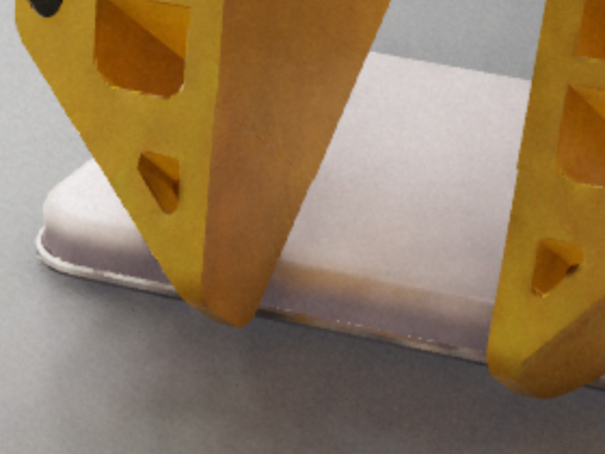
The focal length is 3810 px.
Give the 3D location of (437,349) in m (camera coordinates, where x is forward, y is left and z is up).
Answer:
(0.418, -0.015, -0.013)

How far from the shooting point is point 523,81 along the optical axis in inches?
18.46

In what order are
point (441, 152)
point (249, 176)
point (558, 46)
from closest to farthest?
point (558, 46)
point (249, 176)
point (441, 152)

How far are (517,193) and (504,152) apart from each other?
0.059 m

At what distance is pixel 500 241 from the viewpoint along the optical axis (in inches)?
16.87

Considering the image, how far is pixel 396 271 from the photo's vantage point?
0.422 metres

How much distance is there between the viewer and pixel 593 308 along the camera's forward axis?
389 millimetres

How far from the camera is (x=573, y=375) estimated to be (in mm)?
402

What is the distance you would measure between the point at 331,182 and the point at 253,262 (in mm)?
27

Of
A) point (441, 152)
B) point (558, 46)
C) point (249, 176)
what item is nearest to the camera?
point (558, 46)

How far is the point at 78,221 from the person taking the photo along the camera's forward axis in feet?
1.430

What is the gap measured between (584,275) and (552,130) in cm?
1.5

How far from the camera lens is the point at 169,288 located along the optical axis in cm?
43.2

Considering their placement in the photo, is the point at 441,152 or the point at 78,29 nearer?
the point at 78,29

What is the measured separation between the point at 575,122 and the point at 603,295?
0.018 metres

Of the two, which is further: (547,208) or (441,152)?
(441,152)

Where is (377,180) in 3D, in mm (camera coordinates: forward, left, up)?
(444, -9, 5)

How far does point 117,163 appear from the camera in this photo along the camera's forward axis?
411 millimetres

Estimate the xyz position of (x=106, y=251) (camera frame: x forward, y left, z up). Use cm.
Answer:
(43.5, 2.2, -0.3)

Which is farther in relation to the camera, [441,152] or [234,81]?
[441,152]

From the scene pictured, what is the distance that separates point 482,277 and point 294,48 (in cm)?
3.3

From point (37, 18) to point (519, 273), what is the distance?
0.203ft

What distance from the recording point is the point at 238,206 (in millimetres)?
414
